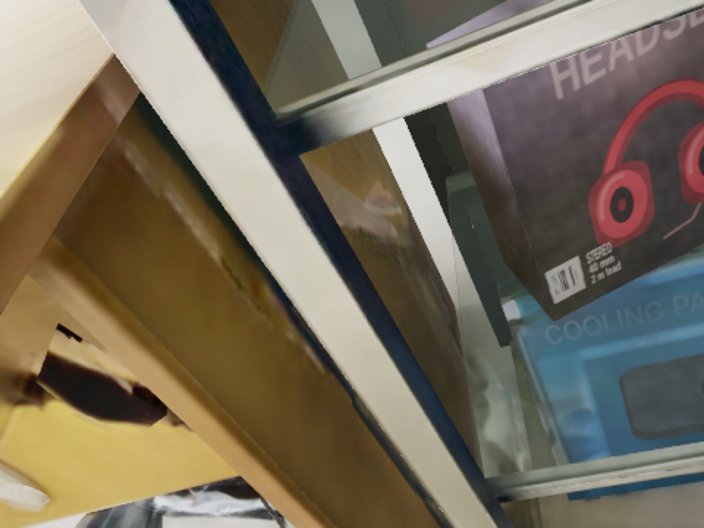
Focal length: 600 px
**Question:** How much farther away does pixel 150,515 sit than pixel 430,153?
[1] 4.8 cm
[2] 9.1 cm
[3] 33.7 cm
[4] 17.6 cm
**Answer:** [3] 33.7 cm

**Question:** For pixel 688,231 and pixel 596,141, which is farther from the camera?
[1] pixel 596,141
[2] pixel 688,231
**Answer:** [2] pixel 688,231

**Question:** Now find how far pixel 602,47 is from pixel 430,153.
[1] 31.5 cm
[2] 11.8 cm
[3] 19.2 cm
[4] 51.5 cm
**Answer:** [1] 31.5 cm

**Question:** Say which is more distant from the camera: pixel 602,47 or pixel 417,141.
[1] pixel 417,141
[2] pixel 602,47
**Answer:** [1] pixel 417,141

